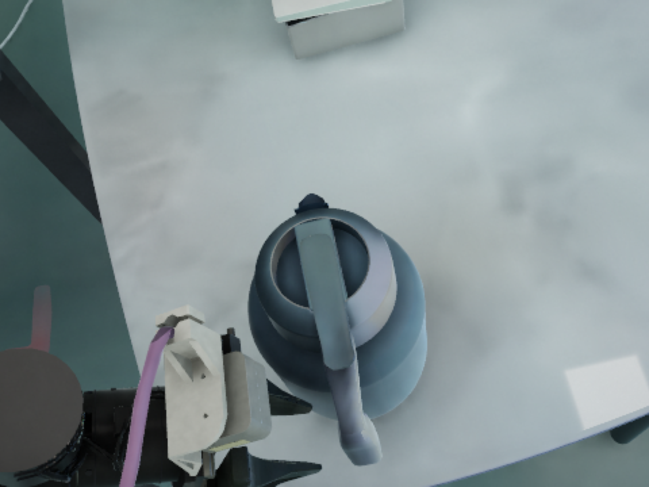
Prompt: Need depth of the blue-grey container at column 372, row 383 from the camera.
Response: Seen from the camera, the blue-grey container at column 372, row 383 lies at a depth of 52.1 cm.

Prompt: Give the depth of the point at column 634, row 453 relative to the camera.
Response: In camera coordinates, the point at column 634, row 453 has a depth of 128.4 cm.

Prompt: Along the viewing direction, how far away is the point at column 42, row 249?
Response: The range from the camera to the point at column 42, row 249 is 165.7 cm.

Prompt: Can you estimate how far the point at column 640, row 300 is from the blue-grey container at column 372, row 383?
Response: The 3D distance between the blue-grey container at column 372, row 383 and the point at column 640, row 300 comes to 29.8 cm.

